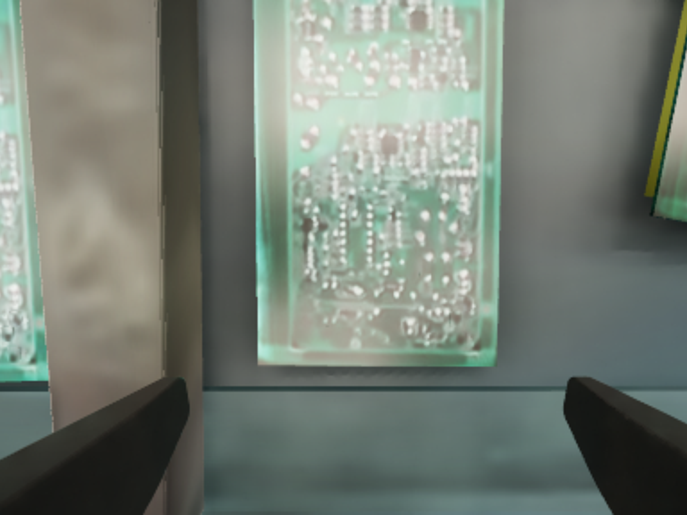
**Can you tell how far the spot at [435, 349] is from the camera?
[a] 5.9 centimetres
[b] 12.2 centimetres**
[b]

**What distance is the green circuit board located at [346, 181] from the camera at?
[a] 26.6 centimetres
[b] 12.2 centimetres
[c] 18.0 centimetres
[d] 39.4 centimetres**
[b]

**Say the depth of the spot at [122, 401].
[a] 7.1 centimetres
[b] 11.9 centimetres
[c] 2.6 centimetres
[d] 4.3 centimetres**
[a]

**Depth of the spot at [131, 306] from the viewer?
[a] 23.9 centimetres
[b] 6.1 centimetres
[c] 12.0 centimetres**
[c]

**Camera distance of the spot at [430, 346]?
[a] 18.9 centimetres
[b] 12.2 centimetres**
[b]

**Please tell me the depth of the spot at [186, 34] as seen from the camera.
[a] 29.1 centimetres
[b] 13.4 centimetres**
[b]

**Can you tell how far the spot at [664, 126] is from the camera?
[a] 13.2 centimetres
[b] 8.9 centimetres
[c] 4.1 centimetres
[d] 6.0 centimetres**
[a]

